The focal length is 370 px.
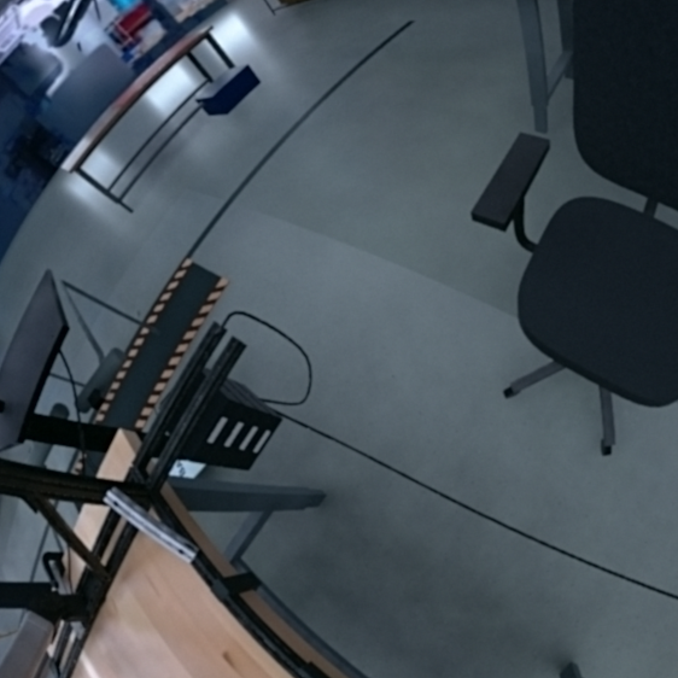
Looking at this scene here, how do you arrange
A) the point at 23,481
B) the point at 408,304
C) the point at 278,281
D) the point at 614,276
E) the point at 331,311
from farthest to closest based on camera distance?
1. the point at 278,281
2. the point at 331,311
3. the point at 408,304
4. the point at 614,276
5. the point at 23,481

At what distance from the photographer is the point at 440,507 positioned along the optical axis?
42.09 inches

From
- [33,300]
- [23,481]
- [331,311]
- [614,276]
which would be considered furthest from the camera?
[331,311]

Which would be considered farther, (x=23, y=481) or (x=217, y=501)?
(x=217, y=501)

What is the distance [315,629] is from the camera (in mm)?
1055

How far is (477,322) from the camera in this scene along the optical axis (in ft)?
4.093

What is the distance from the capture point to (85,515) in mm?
581

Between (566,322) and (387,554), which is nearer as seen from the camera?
(566,322)

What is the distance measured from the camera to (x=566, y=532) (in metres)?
0.866

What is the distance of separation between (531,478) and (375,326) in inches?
31.16

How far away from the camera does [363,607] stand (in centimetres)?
102.9

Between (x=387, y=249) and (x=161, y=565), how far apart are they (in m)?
1.388

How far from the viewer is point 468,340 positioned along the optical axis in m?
1.238

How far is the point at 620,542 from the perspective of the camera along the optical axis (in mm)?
770

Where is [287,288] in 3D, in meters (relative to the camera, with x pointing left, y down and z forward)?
(0.237, -0.231, 1.684)

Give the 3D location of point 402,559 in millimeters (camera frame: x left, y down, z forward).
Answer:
(-201, 722, 1051)

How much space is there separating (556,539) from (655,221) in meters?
0.943

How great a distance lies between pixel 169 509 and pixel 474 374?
1015mm

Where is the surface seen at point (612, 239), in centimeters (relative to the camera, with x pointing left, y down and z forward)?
(-63.7, -23.5, 67.7)

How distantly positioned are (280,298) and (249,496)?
1.000 meters

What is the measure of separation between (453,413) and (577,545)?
0.614m

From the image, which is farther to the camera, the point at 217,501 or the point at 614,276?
the point at 217,501

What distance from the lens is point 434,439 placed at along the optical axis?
1163mm
